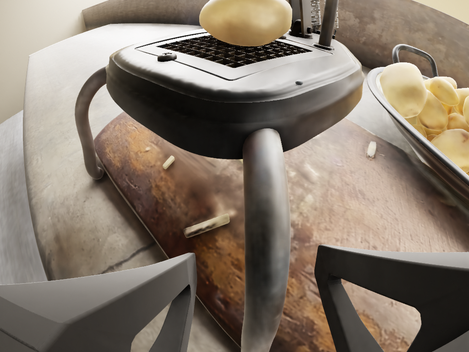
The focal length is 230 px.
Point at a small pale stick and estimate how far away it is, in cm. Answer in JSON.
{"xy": [213, 225], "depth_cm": 19.8}
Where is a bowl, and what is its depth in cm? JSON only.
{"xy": [412, 138], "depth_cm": 24.3}
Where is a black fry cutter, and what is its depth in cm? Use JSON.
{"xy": [194, 99], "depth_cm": 9.7}
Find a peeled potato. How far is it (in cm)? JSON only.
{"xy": [409, 104], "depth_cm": 27.0}
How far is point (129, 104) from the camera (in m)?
0.129
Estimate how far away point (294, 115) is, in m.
0.104
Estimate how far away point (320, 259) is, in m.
0.085
